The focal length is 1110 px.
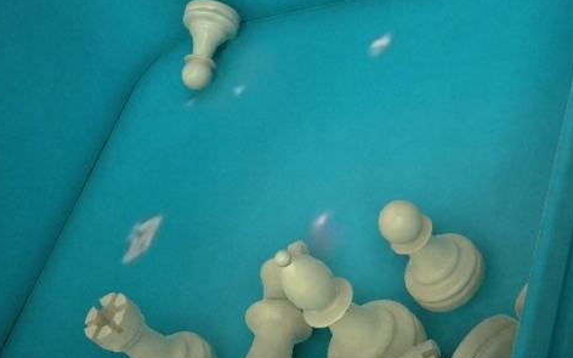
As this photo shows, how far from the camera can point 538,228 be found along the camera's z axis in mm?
216

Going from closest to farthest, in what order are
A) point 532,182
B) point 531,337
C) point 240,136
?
point 531,337, point 532,182, point 240,136

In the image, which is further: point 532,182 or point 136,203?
point 136,203

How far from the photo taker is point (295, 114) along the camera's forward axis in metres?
0.284

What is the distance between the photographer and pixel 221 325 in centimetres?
25.2

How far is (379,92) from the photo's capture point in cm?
27.0

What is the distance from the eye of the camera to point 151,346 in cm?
23.6

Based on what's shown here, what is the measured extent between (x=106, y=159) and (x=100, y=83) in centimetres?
2.3

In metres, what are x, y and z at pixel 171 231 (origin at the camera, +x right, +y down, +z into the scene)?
(-0.029, 0.013, 0.284)

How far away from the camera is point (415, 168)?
24.7 cm

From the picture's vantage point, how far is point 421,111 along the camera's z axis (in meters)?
0.257

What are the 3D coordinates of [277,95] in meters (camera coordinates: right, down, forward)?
(-0.002, -0.022, 0.294)

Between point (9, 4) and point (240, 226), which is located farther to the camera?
point (9, 4)

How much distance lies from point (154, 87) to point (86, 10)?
30mm

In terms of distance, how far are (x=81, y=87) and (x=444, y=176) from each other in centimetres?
12.6

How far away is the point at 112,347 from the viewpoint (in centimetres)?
23.1

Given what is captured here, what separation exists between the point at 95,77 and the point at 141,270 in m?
0.071

